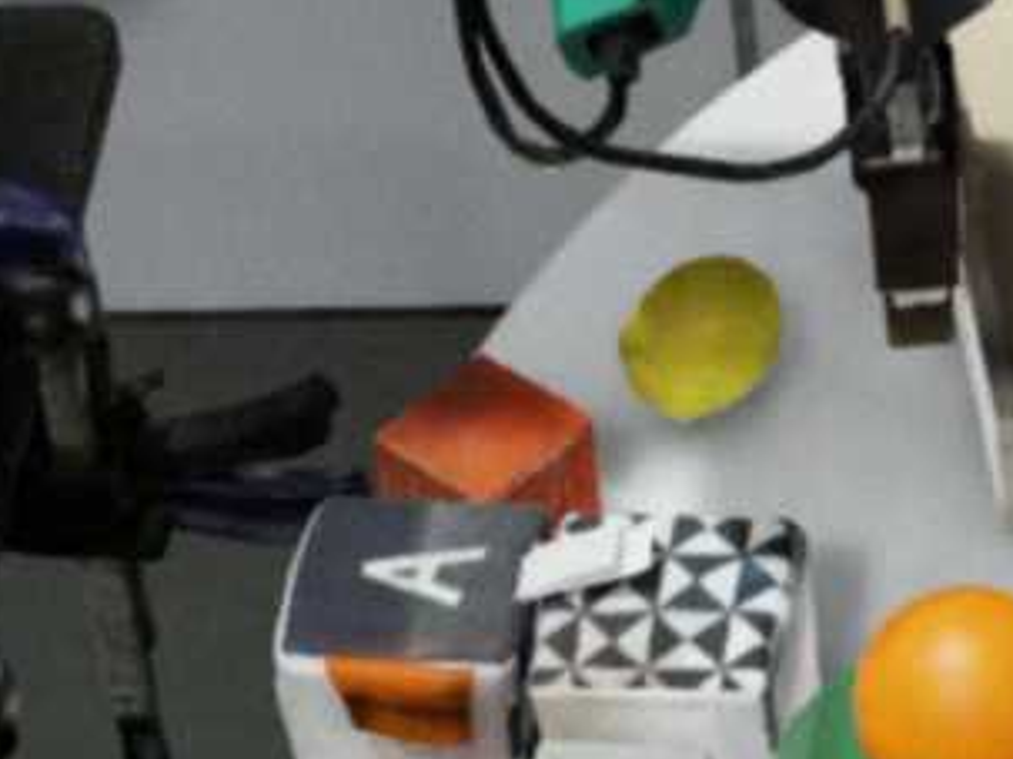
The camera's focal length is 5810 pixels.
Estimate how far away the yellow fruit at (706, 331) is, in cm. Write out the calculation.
Real size ≈ 6.1 cm
Edge pixels: (641, 397), (765, 274)
Apparent size = √((765 - 641)² + (397 - 274)²) = 175 px
Distance = focal length × real size / apparent size = 5810 × 6.1 / 175 = 202.5 cm
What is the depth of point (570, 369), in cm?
204.7
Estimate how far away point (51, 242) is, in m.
2.014
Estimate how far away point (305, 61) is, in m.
3.069
